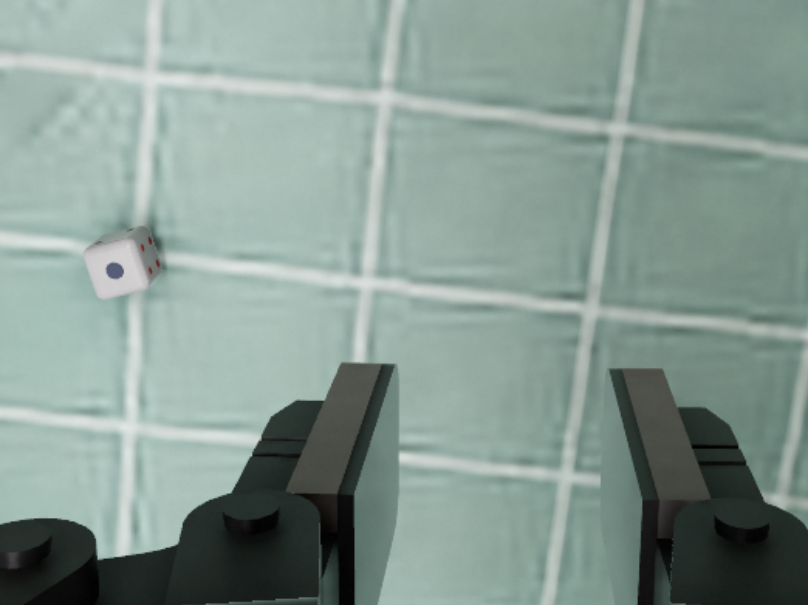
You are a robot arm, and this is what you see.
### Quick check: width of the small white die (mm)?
Probably around 14 mm.

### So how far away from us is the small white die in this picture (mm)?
Depth: 245 mm.

